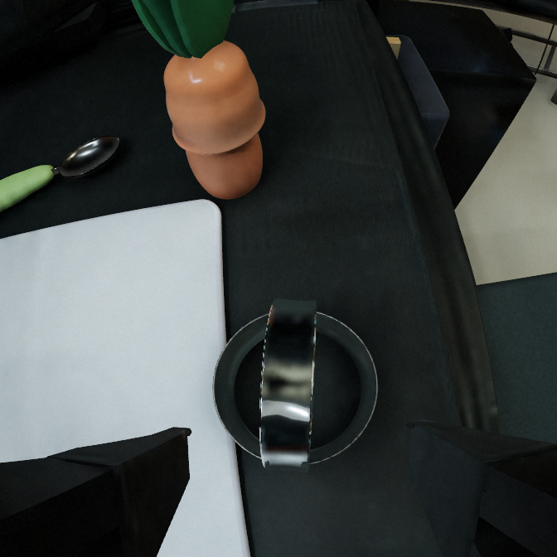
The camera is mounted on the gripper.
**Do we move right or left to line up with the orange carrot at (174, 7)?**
left

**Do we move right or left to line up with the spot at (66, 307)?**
left

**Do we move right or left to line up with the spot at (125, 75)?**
left

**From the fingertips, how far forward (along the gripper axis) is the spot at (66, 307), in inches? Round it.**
3 inches

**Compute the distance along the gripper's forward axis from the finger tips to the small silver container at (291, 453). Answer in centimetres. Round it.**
1 centimetre

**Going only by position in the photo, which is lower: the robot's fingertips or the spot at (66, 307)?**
the robot's fingertips

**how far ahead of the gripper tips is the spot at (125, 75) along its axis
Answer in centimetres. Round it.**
18 centimetres

